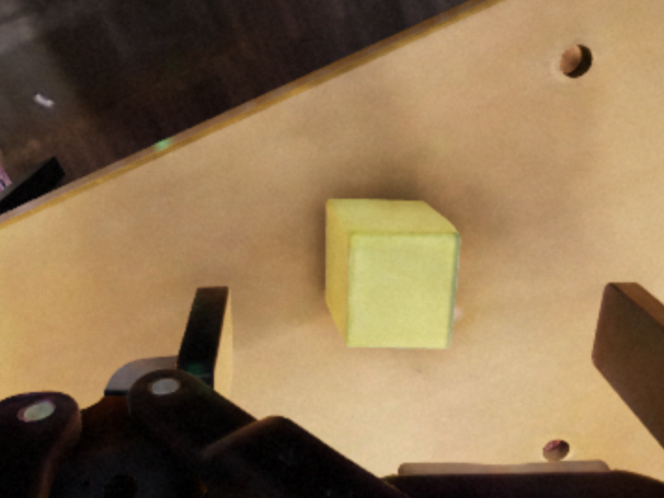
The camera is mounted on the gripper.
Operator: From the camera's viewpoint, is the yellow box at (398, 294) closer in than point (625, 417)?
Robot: yes
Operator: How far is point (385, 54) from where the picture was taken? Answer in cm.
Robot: 18.3 cm
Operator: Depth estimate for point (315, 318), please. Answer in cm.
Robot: 21.3 cm
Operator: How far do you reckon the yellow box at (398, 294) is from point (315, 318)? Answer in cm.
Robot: 4.2 cm
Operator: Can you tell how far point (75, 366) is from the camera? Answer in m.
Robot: 0.211 m
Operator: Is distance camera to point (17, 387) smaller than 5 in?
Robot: no
